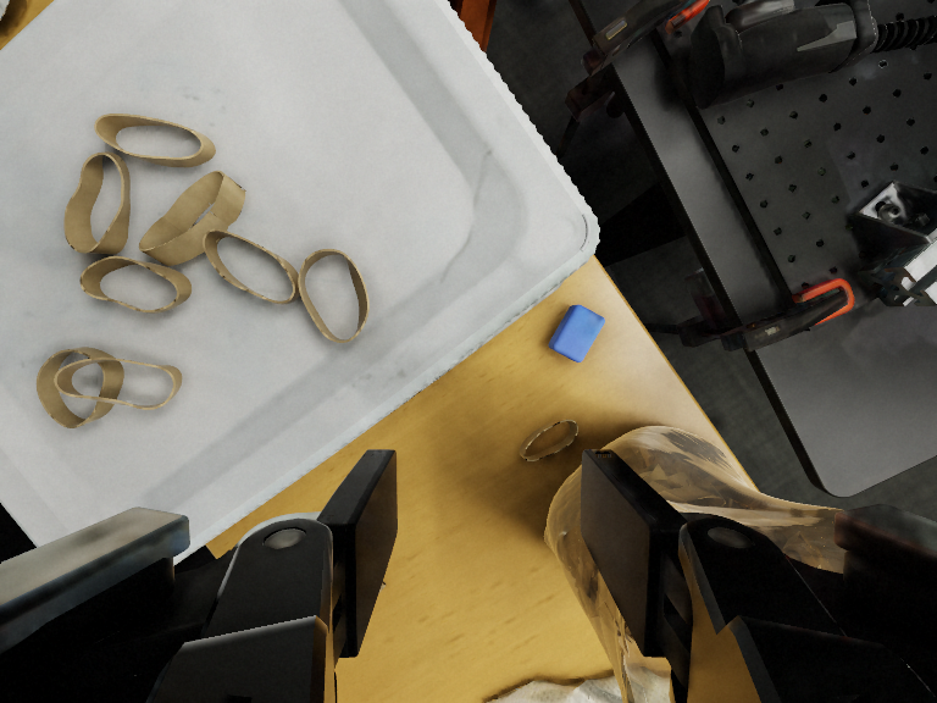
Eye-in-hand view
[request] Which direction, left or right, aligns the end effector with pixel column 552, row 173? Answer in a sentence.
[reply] Pixel column 552, row 173 lies to the gripper's right.
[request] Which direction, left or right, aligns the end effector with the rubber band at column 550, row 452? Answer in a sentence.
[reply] The rubber band at column 550, row 452 lies to the gripper's right.
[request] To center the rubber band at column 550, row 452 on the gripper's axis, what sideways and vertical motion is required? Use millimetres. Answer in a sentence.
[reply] Aligning the claw with the rubber band at column 550, row 452 in the gripper's frame takes 68 millimetres right and 83 millimetres down.
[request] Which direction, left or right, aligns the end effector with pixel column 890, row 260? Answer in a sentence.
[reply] Pixel column 890, row 260 lies to the gripper's right.
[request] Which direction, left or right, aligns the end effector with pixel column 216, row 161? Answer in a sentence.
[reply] Pixel column 216, row 161 lies to the gripper's left.
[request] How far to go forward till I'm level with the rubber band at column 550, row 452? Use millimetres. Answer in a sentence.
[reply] The gripper's remaining advance to be level with the rubber band at column 550, row 452 is 261 millimetres.
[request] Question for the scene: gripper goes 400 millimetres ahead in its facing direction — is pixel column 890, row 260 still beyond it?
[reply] No
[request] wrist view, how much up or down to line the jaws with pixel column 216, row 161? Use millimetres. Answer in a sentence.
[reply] The tool-frame vertical offset from the gripper line to pixel column 216, row 161 comes out to 120 millimetres up.
